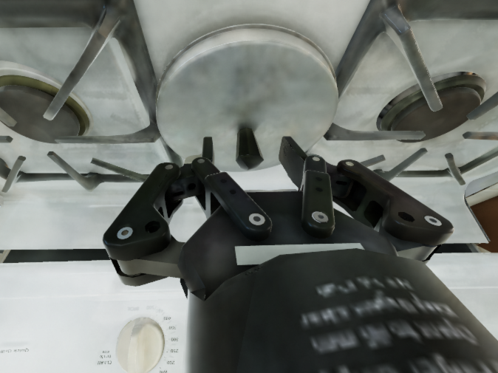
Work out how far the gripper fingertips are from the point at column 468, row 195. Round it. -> 43 cm
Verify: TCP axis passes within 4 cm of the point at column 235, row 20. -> no
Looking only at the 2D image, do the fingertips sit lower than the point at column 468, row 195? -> no
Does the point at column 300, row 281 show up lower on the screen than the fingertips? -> yes
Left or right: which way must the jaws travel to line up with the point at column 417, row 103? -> right
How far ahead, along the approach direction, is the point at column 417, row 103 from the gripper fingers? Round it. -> 3 cm
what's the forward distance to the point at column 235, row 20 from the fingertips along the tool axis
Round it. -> 1 cm
